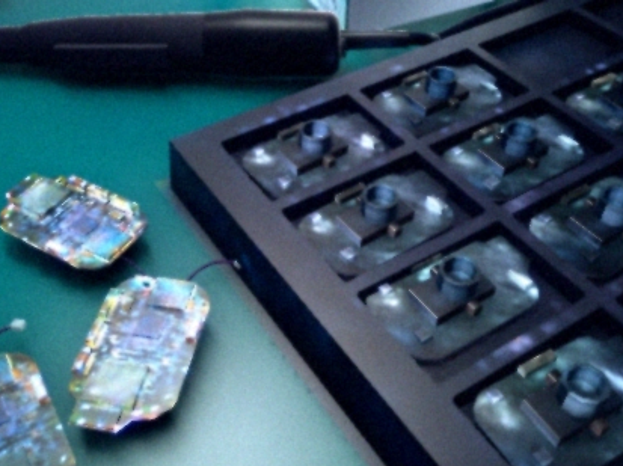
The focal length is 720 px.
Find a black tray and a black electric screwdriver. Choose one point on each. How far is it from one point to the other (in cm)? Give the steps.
Black tray: at (599, 39), depth ≈ 39.3 cm
Black electric screwdriver: at (107, 39), depth ≈ 38.5 cm
Gap in the image plane ≈ 26.4 cm
Depth gap = 39.3 - 38.5 = 0.8 cm
Distance = sqrt(gap in the image plane^2 + depth gap^2) = sqrt(26.4^2 + 0.8^2) = 26.4 cm
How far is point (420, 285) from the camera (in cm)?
26.1
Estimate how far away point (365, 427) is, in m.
0.246
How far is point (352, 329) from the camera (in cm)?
24.8
